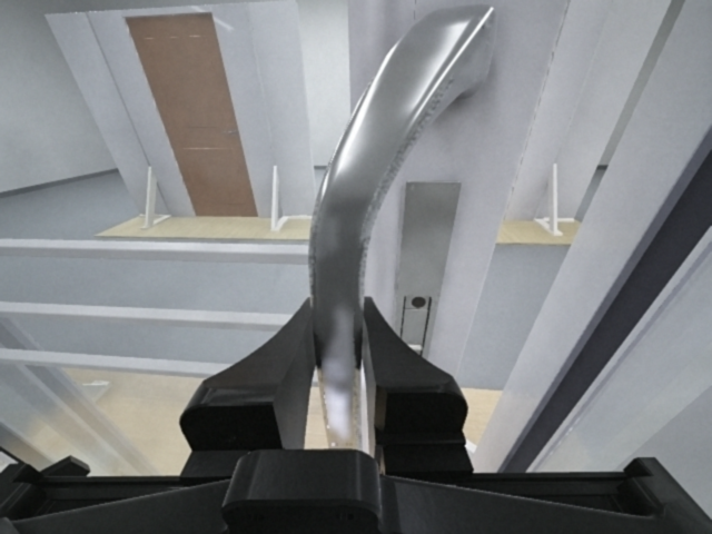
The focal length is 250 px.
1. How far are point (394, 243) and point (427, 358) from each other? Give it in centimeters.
About 9.8 centimeters apart.
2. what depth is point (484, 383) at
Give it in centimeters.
It's about 122.0 centimeters away.
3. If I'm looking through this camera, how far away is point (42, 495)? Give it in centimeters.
It's about 6.3 centimeters away.
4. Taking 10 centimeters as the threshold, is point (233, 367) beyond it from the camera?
no
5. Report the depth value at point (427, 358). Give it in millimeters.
189 millimeters, roughly.
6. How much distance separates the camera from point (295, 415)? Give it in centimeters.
Somewhere near 8.2 centimeters.
